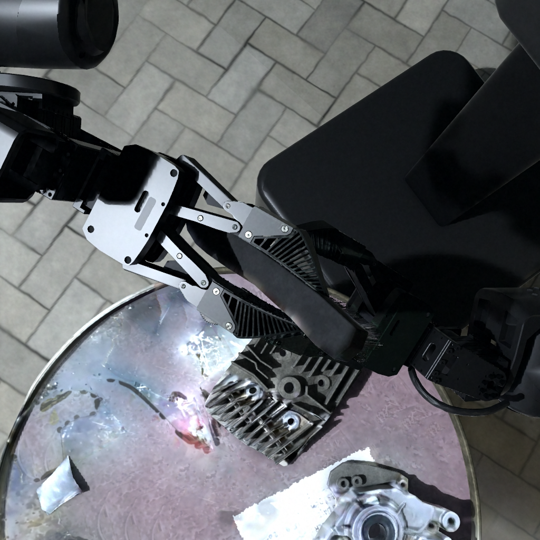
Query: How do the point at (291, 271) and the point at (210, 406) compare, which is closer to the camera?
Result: The point at (291, 271), by the look of it.
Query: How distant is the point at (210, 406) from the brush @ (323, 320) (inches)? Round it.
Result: ~13 inches
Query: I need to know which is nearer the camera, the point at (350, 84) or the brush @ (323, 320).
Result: The brush @ (323, 320), by the look of it.
